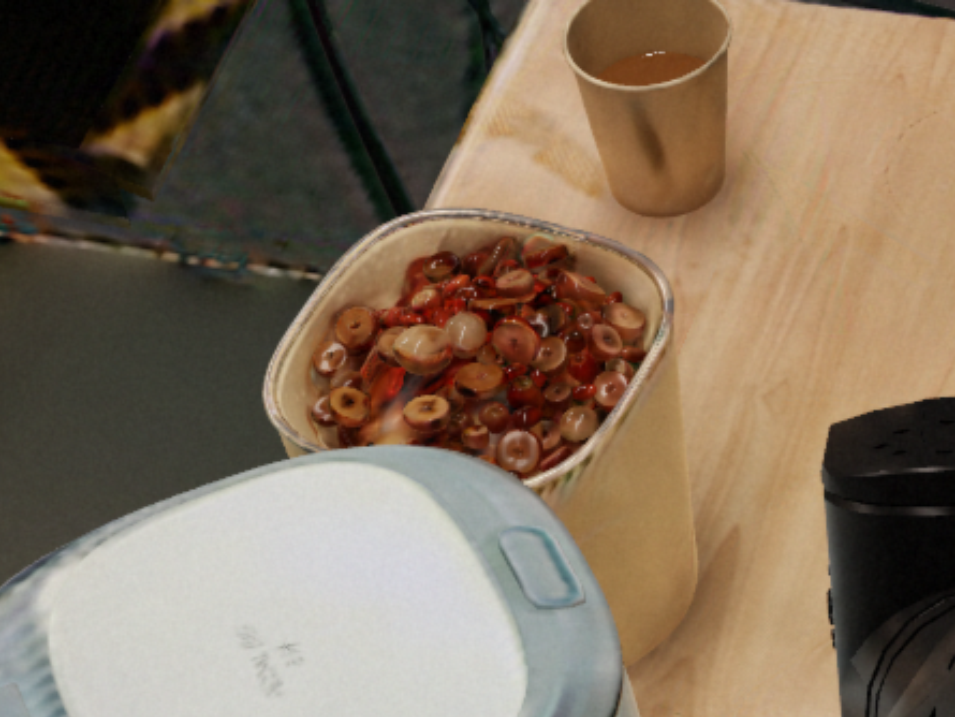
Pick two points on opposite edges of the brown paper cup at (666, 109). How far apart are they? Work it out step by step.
Physical span ≈ 6.1 cm
Edge pixels: (583, 109), (727, 109)
Apparent span = 727 - 583 = 144 px
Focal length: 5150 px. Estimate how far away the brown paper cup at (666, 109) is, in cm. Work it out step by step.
Distance = focal length * physical span / apparent span = 5150 * 6.1 / 144 = 218.2 cm
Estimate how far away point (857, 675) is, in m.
1.542
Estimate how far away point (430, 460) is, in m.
1.764
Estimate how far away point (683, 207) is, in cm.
220.5
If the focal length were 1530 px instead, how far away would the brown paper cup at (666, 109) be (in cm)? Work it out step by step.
Distance = focal length * physical span / apparent span = 1530 * 6.1 / 144 = 64.8 cm
